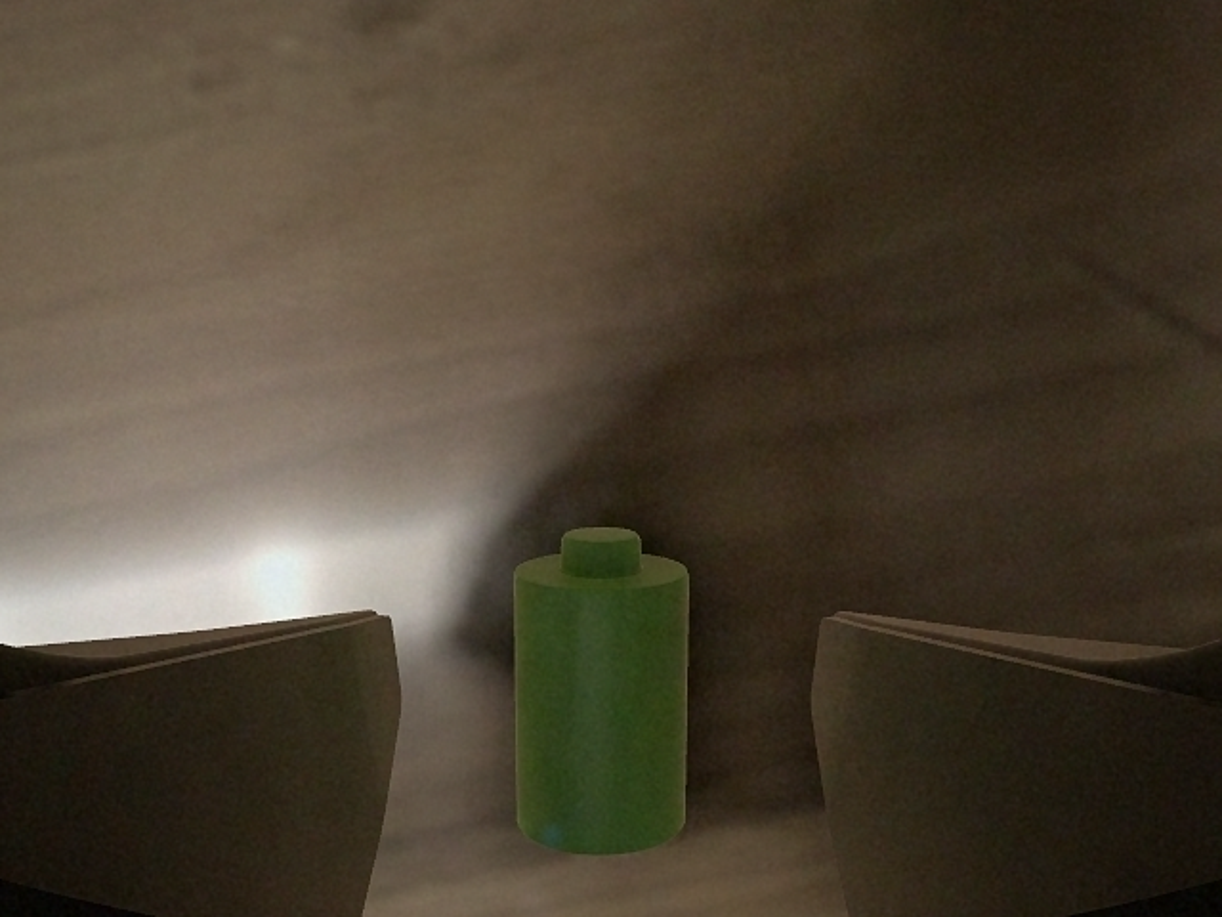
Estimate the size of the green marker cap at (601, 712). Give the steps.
Actual size ≈ 3.0 cm
Edge pixels: (601, 527), (601, 855)
Apparent size = 855 − 527 = 328 px
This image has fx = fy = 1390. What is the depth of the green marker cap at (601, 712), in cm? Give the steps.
Distance from the camera = focal length × actual size ÷ apparent size = 1390 × 3.0 ÷ 328 = 12.7 cm
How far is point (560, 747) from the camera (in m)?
0.12
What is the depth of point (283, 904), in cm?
8.9
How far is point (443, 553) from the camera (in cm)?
13.8
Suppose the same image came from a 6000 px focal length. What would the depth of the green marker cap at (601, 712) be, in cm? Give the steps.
Distance from the camera = focal length × actual size ÷ apparent size = 6000 × 3.0 ÷ 328 = 54.9 cm
